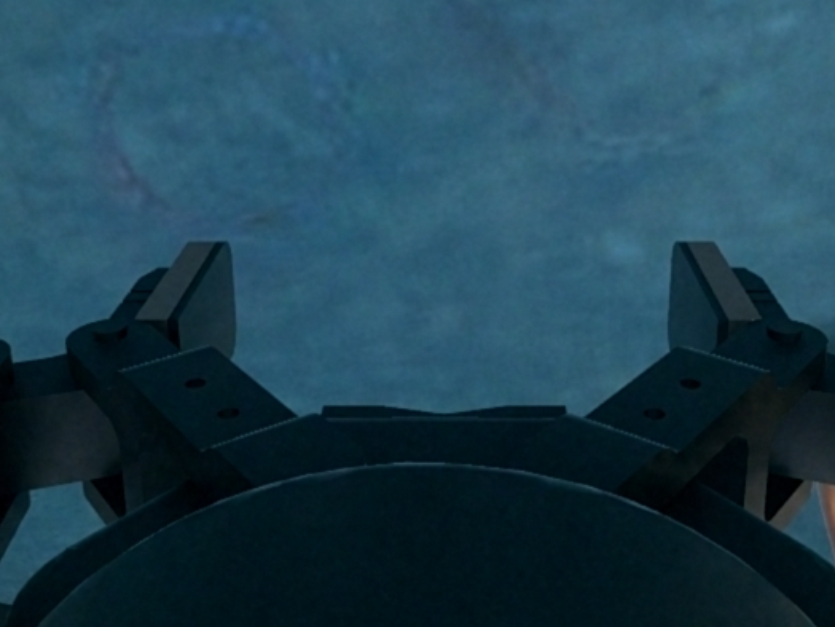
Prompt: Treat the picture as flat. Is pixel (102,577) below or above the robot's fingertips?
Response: below

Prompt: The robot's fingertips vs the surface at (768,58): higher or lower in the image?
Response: lower

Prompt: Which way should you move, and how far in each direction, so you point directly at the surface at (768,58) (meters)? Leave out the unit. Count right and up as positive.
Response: +0.081, +0.025

